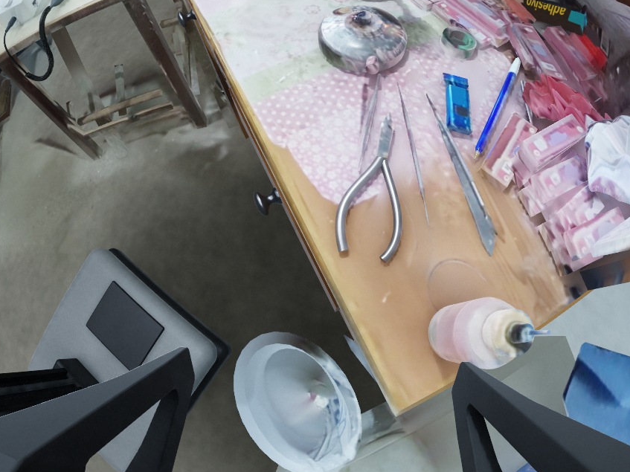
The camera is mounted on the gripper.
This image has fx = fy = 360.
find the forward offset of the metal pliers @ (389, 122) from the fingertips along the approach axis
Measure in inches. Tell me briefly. Approximately 9.4 in.
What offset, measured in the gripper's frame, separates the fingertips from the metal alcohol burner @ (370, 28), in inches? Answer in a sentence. That's 1.3 in right, 6.3 in up and 10.7 in forward.
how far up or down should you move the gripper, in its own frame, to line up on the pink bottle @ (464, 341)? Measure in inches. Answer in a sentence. In gripper coordinates, the vertical correction needed to align with the pink bottle @ (464, 341) is 1.8 in down.
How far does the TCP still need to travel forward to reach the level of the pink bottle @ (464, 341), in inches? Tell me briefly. Approx. 3.1 in.
